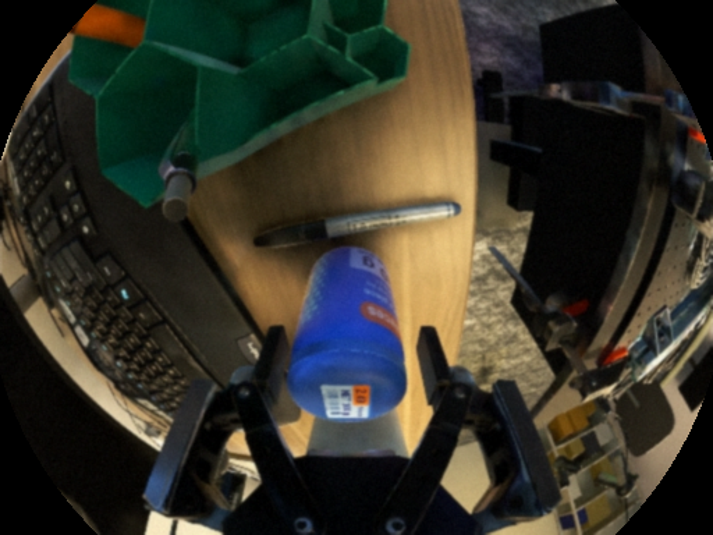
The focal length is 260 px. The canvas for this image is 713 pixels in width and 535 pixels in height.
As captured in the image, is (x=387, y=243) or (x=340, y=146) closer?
(x=340, y=146)

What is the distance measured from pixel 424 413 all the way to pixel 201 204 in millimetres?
356

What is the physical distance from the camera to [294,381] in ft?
0.317

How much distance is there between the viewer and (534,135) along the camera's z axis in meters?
0.600

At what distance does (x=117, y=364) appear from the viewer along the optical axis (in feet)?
0.605

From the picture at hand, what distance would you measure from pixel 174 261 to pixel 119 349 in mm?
147

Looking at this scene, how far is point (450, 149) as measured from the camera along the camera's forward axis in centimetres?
13.8

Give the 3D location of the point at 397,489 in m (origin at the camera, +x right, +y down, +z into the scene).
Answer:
(0.012, 0.065, 0.055)

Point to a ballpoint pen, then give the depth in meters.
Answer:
(171,172), 0.045 meters

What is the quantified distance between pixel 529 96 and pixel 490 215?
0.448m

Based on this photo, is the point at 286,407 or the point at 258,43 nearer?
the point at 258,43

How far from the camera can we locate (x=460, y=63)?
10.8 centimetres

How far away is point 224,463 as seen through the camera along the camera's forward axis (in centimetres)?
36.7

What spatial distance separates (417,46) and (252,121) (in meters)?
0.101

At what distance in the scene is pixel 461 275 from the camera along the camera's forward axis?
0.187m

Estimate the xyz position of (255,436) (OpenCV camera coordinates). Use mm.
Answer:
(-34, 57, 68)

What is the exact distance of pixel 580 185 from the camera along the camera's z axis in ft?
0.813

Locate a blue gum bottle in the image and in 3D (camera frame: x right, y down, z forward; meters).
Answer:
(351, 385), at (-0.002, 0.046, 0.094)
